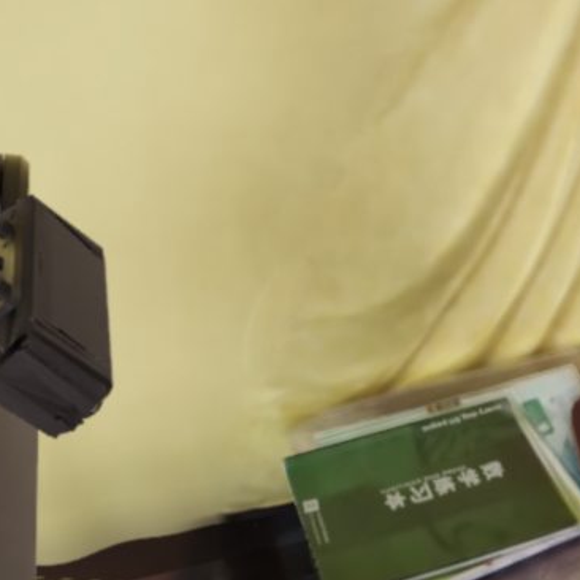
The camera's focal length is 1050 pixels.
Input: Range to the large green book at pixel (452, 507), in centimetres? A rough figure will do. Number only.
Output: 106
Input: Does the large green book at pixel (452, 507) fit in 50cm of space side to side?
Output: Yes
